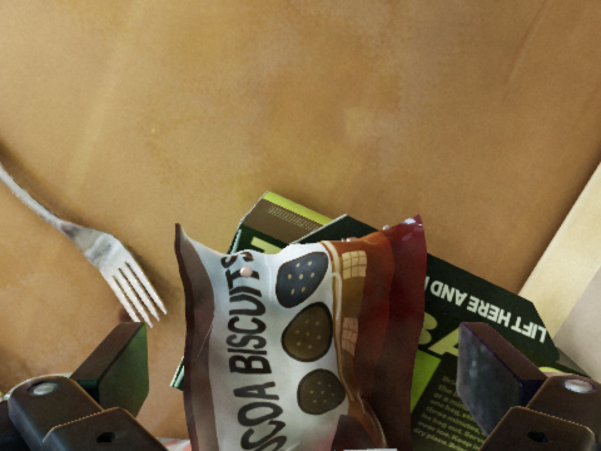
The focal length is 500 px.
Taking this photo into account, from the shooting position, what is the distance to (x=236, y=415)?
145 mm

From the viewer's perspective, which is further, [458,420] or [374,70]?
[374,70]

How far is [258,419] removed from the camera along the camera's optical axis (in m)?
0.14

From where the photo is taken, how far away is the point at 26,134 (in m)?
0.25

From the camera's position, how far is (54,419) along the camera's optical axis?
3.21 inches

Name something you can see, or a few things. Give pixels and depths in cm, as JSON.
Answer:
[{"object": "snack packet", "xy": [269, 387], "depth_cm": 14.3}]

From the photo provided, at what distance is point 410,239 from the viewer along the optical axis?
0.16 meters

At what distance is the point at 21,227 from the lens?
0.870 feet

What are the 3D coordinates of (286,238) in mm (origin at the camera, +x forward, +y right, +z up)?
(182, -5, -5)

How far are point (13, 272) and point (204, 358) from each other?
18.3 cm

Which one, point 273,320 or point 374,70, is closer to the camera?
point 273,320

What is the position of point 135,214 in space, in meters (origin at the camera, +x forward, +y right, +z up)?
(0.260, -0.085, 0.006)

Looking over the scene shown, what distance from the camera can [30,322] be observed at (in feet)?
0.91

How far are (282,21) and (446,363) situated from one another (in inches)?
6.53

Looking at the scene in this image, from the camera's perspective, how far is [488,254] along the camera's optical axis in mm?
253

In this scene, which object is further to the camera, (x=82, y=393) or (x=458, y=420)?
(x=458, y=420)

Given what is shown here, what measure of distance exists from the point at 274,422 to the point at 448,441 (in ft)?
0.27

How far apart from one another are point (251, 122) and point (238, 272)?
122mm
